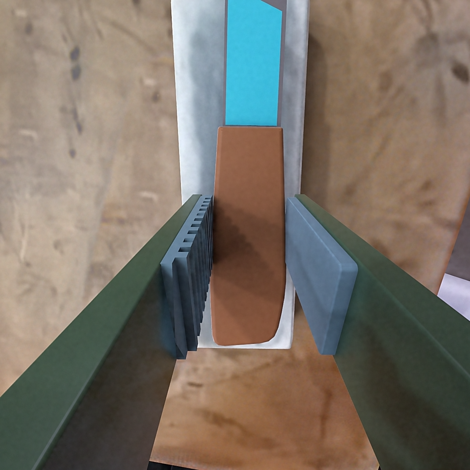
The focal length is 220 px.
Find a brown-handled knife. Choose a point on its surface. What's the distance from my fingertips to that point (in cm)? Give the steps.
Where the fingertips would meet: pixel (247, 225), depth ~ 8.4 cm
Brown-handled knife: pixel (245, 308), depth ~ 8.3 cm
Forward = object depth - fingertip depth = 8.3 - 8.4 = -0.1 cm
Right of the fingertips ~ -0.1 cm
Down from the fingertips ~ 3.1 cm
Straight-line distance = sqrt(forward**2 + right**2 + down**2) = sqrt((-0.1)**2 + (-0.1)**2 + 3.1**2) = 3.1 cm
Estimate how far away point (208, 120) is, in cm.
10.4
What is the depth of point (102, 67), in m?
0.13
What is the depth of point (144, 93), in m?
0.13
